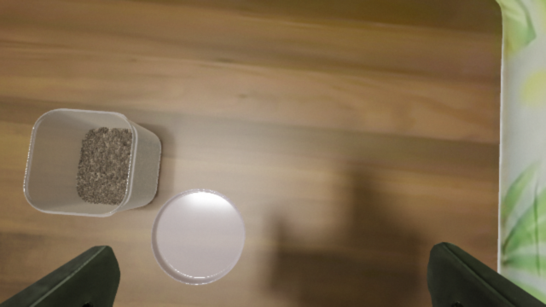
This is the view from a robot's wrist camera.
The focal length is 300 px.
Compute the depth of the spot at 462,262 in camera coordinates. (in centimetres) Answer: Approximately 7.6 cm.
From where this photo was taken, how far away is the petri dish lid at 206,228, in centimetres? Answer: The depth is 30.6 cm.
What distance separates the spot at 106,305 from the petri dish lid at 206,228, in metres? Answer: I get 0.225 m.
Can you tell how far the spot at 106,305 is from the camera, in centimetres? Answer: 8.4 cm, roughly.
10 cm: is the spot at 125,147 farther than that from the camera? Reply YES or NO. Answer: YES
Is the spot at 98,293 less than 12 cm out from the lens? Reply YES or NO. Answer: YES
